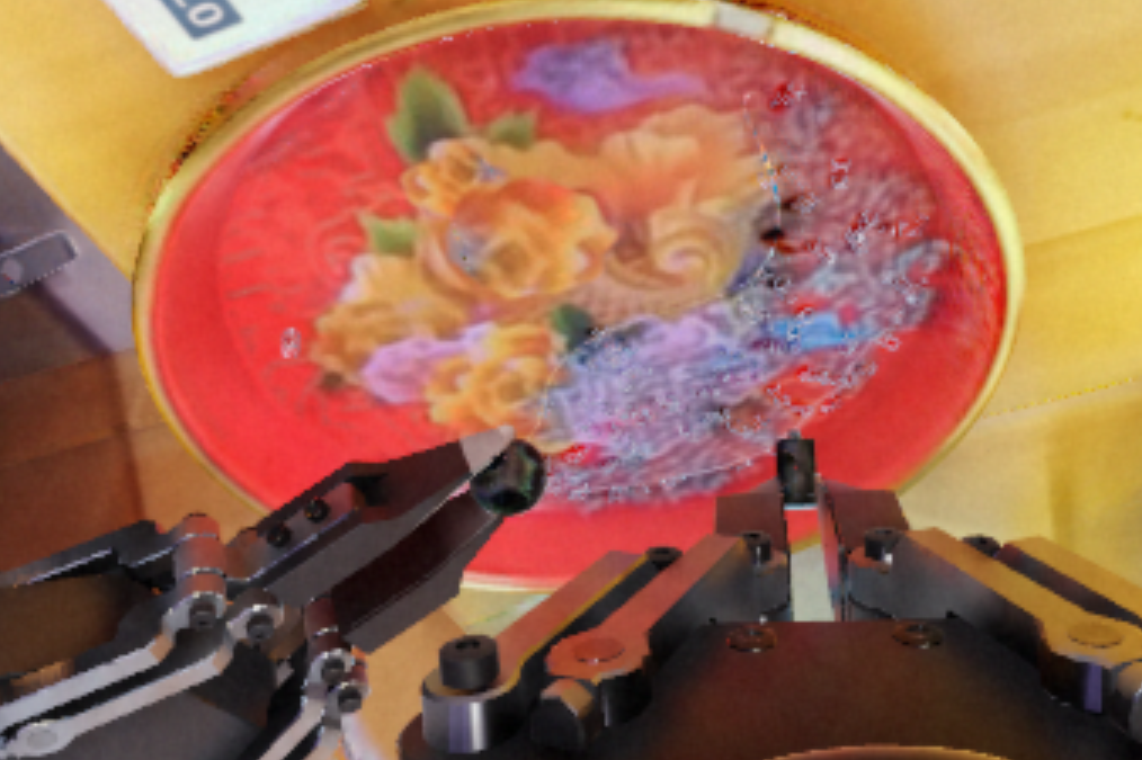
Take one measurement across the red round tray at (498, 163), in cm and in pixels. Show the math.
Physical span ≈ 20.5 cm
Edge pixels: (135, 262), (1020, 234)
Span in the image = √((1020 − 135)² + (262 − 234)²) = 885 px
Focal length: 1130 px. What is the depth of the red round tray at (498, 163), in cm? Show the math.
Depth = focal length × physical span ÷ span in the image = 1130 × 20.5 ÷ 885 = 26.2 cm
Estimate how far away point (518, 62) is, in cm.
25.6
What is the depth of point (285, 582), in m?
0.245
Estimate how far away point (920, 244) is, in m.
0.311
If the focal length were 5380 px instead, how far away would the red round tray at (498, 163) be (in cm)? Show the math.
Depth = focal length × physical span ÷ span in the image = 5380 × 20.5 ÷ 885 = 124.6 cm
